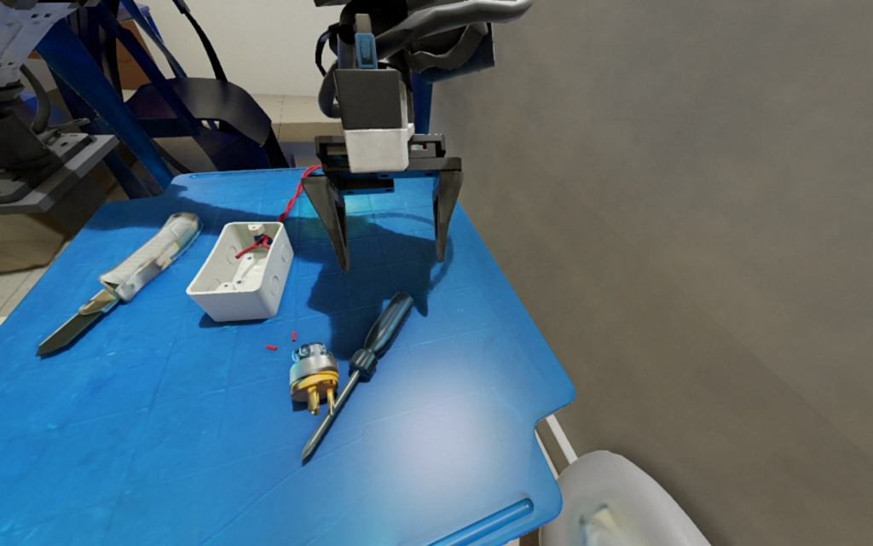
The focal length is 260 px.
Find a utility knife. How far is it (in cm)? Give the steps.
Location: (163, 255)
Edges: (104, 272), (129, 301)
Size in pixels = √((129 - 104)² + (301 - 272)²) = 38 px
True size ≈ 3.9 cm
Depth = focal length × true size / size in pixels = 260 × 3.9 / 38 = 26.7 cm
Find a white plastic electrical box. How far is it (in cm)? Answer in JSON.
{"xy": [258, 295], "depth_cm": 24.1}
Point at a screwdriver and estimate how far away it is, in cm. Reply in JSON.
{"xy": [396, 319], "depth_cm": 25.9}
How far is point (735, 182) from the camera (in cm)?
28.2
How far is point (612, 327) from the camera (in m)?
0.447
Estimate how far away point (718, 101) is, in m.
0.284
